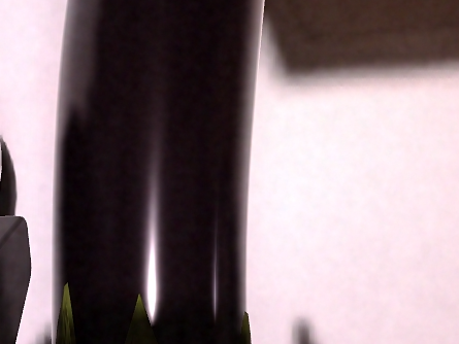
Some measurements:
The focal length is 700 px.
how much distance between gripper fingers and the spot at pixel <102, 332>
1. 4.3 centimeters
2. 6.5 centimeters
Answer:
2. 6.5 centimeters
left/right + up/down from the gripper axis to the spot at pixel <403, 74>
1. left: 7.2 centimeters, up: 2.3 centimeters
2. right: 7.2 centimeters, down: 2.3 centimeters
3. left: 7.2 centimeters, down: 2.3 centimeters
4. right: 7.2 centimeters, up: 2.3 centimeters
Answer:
2. right: 7.2 centimeters, down: 2.3 centimeters
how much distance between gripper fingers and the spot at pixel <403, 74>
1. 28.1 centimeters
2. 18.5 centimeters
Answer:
2. 18.5 centimeters
